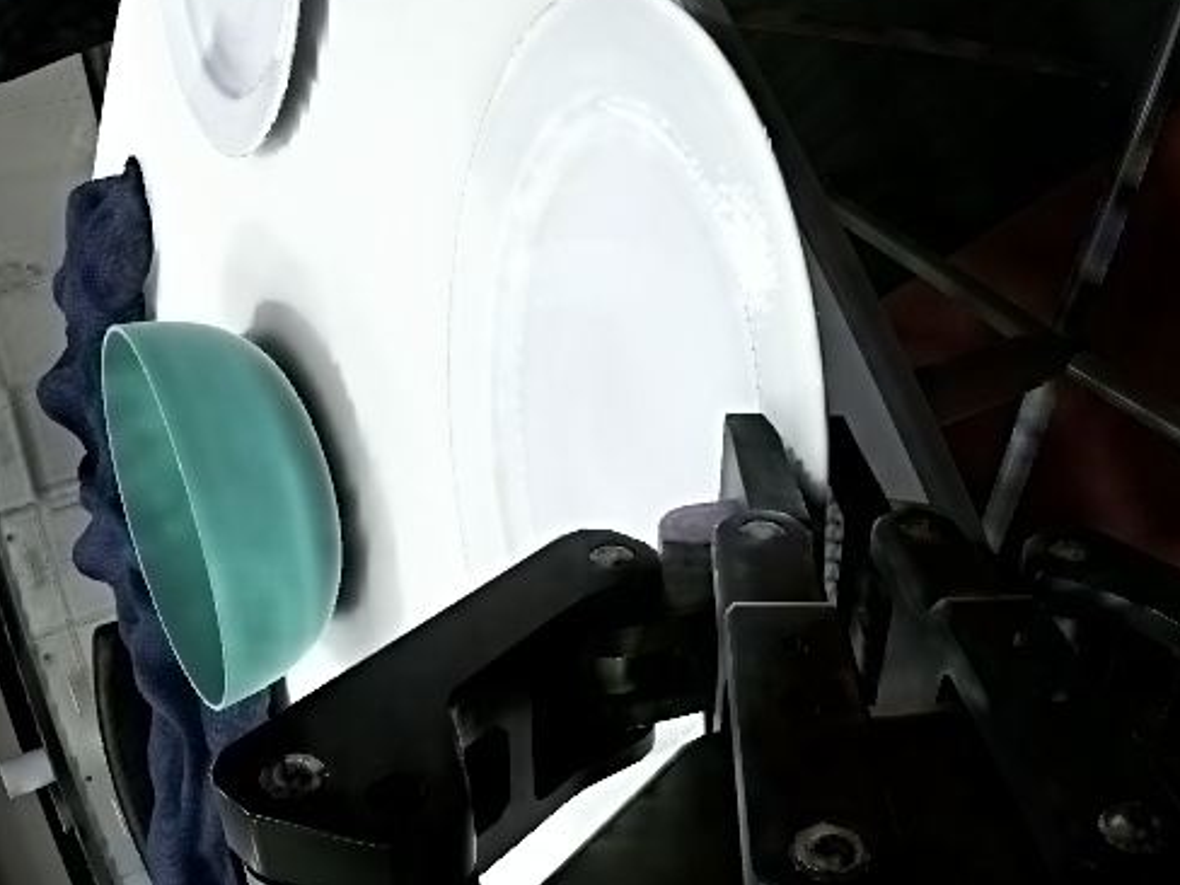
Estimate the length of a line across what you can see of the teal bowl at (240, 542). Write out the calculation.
True span ≈ 14.9 cm
Edges: (178, 322), (280, 679)
Span in pixels = √((280 - 178)² + (679 - 322)²) = 371 px
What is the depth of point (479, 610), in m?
0.114
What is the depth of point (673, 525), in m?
0.142
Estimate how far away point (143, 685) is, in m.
0.637
